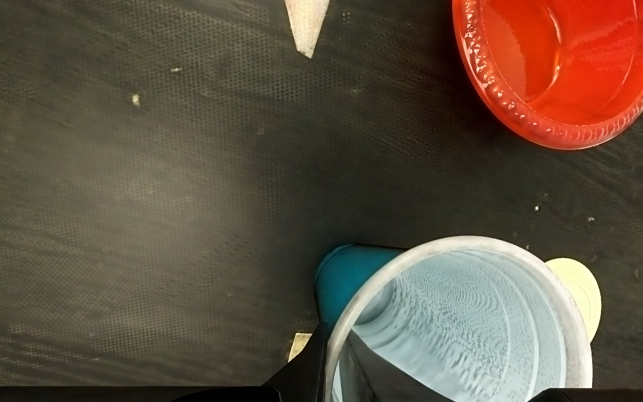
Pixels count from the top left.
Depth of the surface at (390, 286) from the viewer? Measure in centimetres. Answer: I'd estimate 22.2 centimeters.
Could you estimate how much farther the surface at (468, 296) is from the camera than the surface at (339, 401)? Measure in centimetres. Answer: It's 3.2 centimeters farther away.
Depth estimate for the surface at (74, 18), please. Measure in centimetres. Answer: 17.6 centimeters.
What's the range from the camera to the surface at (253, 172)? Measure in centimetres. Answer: I'd estimate 20.2 centimeters.
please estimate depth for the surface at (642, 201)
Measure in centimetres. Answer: 28.6 centimeters or so.
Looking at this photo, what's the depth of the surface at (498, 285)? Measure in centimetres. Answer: 12.6 centimeters, roughly.
